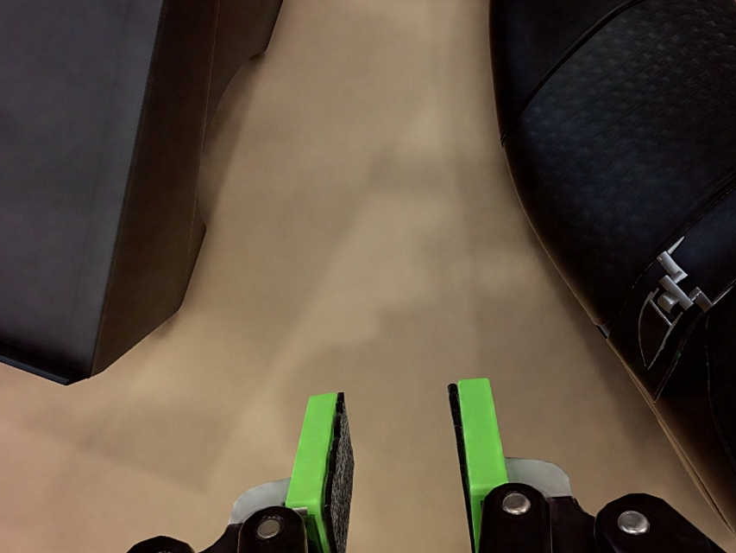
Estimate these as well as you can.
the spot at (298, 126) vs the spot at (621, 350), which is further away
The spot at (298, 126).

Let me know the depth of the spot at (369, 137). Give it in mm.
269 millimeters.

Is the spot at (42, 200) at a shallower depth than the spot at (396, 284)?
Yes.

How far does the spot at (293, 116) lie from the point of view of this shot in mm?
270 millimeters.

